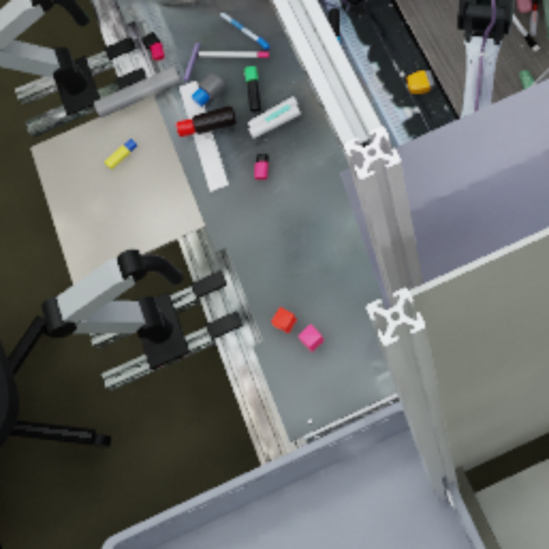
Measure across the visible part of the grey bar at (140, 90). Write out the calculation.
True span: about 19.1 cm
Opposite edges: (96, 110), (178, 73)
Span in pixels = sqrt((178 - 96)^2 + (110 - 73)^2) = 90 px
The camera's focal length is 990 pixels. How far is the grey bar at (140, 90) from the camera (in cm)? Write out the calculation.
Depth = focal length * true span / span in pixels = 990 * 19.1 / 90 = 210.1 cm
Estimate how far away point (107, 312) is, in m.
1.736
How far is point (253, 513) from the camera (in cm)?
172.2
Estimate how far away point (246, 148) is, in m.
2.048
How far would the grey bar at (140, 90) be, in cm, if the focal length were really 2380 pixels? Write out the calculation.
Depth = focal length * true span / span in pixels = 2380 * 19.1 / 90 = 505.1 cm
